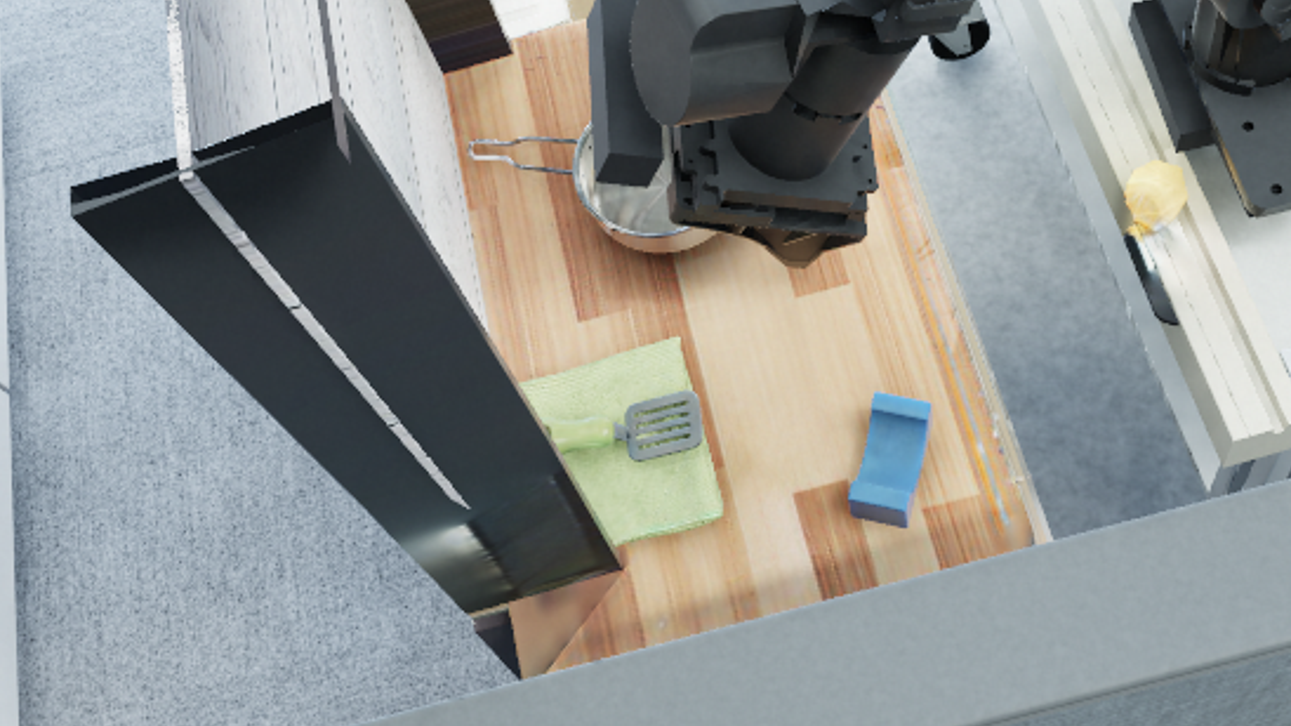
width of the blue block @ <870, 498> in scene - 0.029 meters.
physical length of the blue block @ <870, 498> - 0.065 meters.
viewer distance to the blue block @ <870, 498> - 0.806 meters.
the spatula @ <585, 430> depth (from camera) - 0.853 meters.
